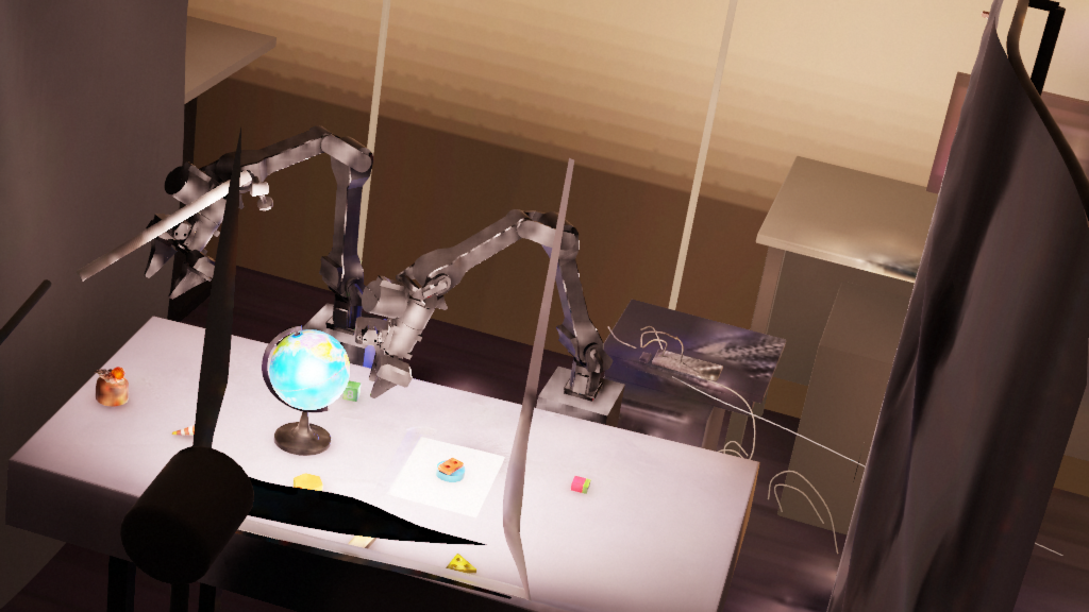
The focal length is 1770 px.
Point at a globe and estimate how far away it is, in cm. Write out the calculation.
Location: (316, 384)
Endpoints: (282, 450), (316, 330)
Apparent size = √((316 - 282)² + (450 - 330)²) = 125 px
Real size ≈ 22.6 cm
Distance = focal length × real size / apparent size = 1770 × 22.6 / 125 = 320.0 cm
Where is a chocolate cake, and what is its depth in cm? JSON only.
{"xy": [117, 390], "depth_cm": 314.7}
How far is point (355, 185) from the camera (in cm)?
339.2
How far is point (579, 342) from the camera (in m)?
3.362
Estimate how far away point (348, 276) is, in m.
3.468
